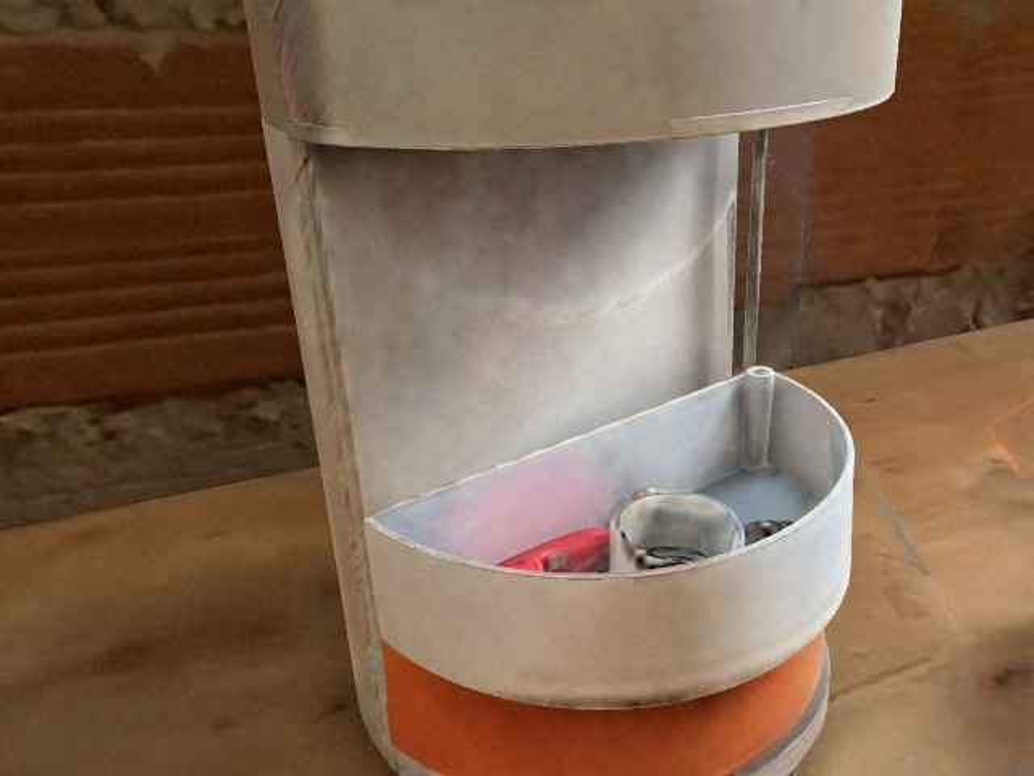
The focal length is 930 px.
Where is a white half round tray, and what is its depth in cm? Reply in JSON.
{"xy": [664, 655], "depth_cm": 13.9}
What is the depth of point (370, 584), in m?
0.157
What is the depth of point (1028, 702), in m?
0.184
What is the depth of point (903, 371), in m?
0.338
